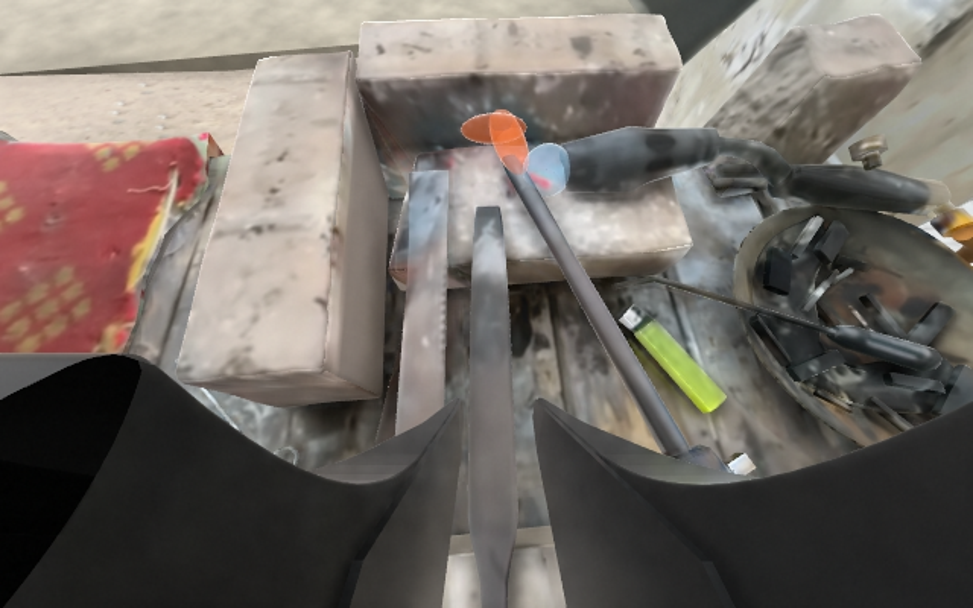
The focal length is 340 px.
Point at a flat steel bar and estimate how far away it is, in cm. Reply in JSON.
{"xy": [431, 371], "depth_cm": 16.8}
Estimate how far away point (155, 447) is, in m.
0.01
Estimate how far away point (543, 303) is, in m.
0.25
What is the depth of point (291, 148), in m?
0.18
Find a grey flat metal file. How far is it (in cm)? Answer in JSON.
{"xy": [491, 326], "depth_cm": 17.8}
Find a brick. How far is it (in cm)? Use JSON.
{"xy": [782, 96], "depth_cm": 23.5}
